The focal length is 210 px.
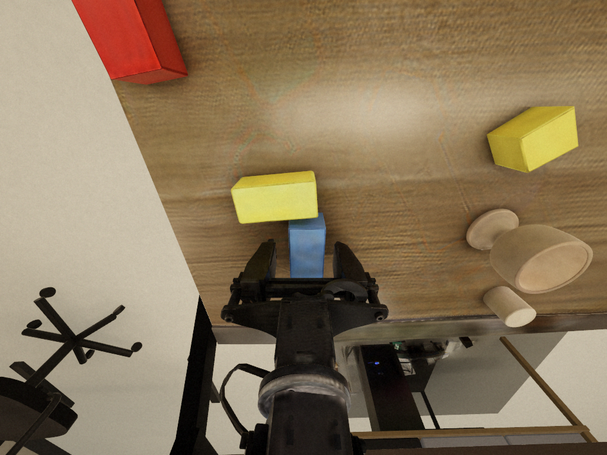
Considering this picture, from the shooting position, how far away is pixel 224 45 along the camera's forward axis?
13.5 centimetres

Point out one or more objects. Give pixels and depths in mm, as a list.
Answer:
- yellow cube [539, 142]: 136 mm
- yellow rectangular block [296, 204]: 157 mm
- wooden cup [533, 272]: 171 mm
- natural wood cylinder [520, 309]: 210 mm

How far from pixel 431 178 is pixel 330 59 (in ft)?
0.389

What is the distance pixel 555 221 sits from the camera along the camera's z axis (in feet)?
0.646

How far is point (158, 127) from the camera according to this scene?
15.7 centimetres

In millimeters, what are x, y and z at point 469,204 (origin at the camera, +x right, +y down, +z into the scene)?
(146, -21, 188)

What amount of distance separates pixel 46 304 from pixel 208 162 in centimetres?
171.3

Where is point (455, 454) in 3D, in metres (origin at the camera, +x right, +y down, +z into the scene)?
(0.109, 0.163, 0.153)

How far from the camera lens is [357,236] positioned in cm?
20.4

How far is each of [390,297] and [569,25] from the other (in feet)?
0.792

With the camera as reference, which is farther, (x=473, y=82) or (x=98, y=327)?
(x=98, y=327)

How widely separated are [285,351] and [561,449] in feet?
0.727

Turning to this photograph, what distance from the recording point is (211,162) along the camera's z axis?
0.170 meters

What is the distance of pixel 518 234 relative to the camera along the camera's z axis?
15.8 centimetres

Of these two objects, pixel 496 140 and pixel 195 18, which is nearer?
pixel 195 18

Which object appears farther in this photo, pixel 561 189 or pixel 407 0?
pixel 561 189

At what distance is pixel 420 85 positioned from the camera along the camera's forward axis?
14.5cm

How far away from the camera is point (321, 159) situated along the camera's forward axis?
0.554 ft
